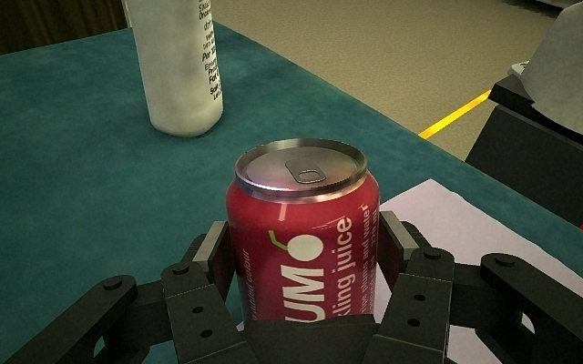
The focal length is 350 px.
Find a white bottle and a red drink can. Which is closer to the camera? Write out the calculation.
White bottle: at (173, 90), depth ≈ 28.5 cm
Red drink can: at (331, 250), depth ≈ 11.9 cm
Depths: 11.9 < 28.5
Closer: red drink can
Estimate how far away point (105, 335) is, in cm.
10.1
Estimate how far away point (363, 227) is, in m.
0.12
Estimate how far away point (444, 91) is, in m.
1.86
